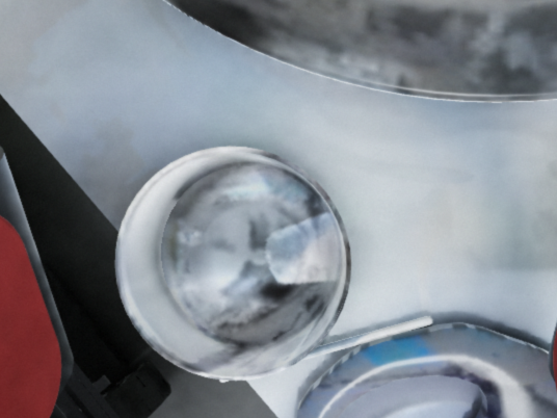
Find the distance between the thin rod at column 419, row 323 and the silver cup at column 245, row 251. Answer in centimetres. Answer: 4
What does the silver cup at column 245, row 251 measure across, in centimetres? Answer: 4
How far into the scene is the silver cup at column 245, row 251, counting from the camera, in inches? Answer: 4
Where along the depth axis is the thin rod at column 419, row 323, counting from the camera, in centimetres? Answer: 11
